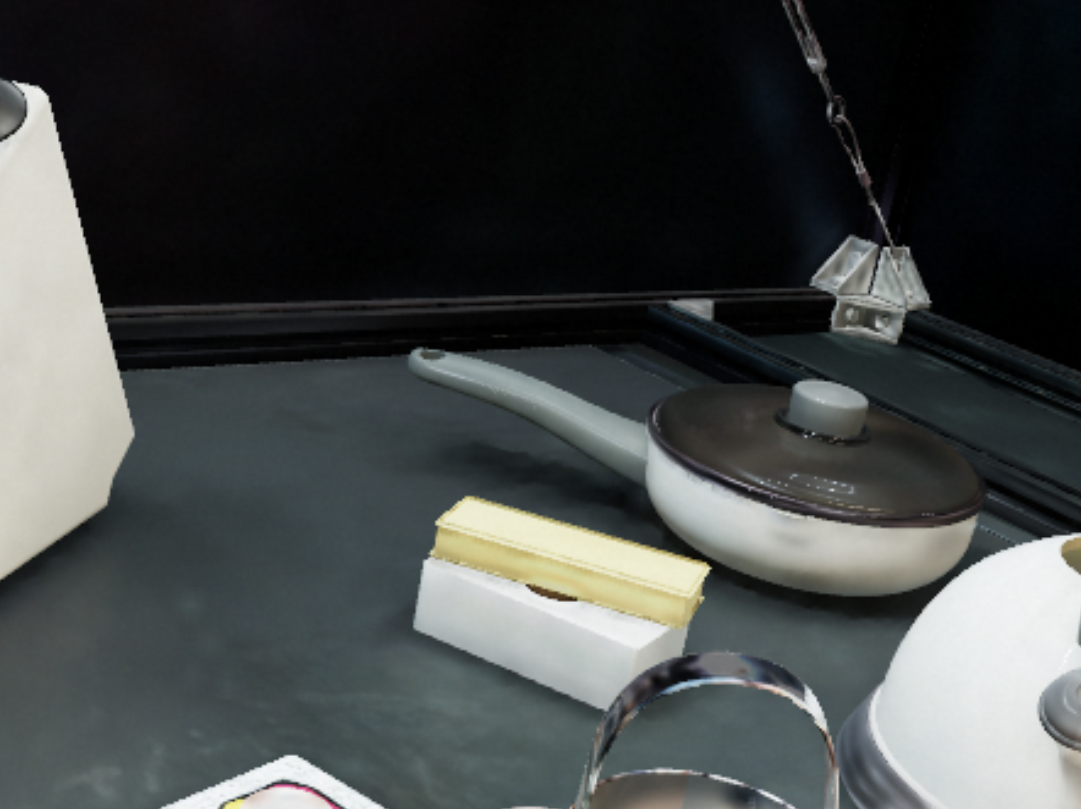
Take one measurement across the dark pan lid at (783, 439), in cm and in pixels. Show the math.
Actual size ≈ 11.9 cm
Edges: (651, 407), (988, 491)
Size in the image = √((988 − 651)² + (491 − 407)²) = 347 px
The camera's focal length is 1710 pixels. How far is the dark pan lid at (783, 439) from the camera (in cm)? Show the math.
Depth = focal length × actual size / size in the image = 1710 × 11.9 / 347 = 58.6 cm
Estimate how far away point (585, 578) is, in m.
0.473
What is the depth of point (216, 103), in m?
0.661
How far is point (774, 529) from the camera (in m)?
0.547
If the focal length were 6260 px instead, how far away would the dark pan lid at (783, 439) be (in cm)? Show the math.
Depth = focal length × actual size / size in the image = 6260 × 11.9 / 347 = 214.7 cm
